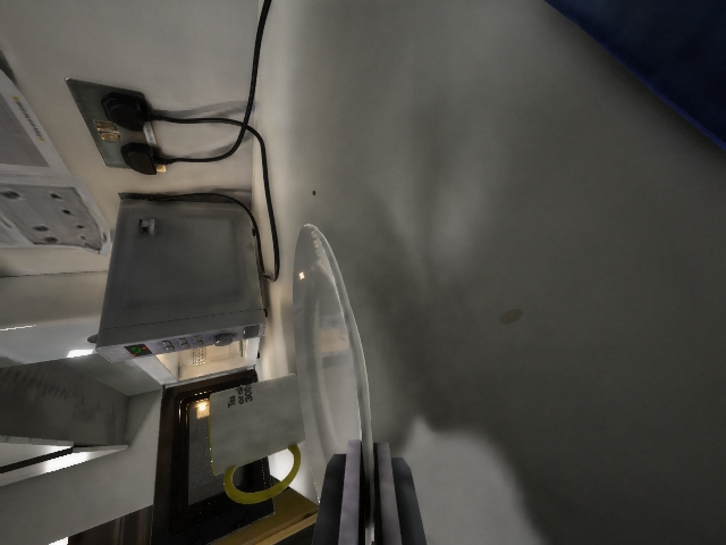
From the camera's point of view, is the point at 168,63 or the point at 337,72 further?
the point at 168,63

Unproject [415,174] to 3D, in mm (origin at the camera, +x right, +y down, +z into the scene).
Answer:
(21, -39, 103)

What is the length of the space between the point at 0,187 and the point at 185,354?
1.658 ft

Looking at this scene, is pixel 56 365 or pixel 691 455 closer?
pixel 691 455

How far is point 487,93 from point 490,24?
1.7cm

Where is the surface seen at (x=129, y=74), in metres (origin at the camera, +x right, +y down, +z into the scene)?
(-0.338, -0.287, 0.377)

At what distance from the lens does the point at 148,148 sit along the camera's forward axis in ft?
1.492

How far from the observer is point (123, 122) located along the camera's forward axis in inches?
15.82

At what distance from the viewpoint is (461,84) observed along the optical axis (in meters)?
0.081

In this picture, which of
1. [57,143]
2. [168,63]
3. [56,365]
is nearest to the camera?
[168,63]

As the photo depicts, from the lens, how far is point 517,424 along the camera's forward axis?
7.3cm

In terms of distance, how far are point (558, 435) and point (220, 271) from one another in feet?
1.789

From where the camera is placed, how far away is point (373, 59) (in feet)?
0.405

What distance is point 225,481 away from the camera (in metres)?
0.259

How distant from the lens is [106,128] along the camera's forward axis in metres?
0.420

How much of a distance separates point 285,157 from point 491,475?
32.3 cm

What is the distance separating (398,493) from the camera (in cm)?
8.3

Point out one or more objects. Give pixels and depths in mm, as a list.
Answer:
- black plug (128, 115): 397 mm
- white plate (332, 341): 167 mm
- white mug (241, 433): 269 mm
- black power cable (277, 274): 384 mm
- wall socket (93, 91): 379 mm
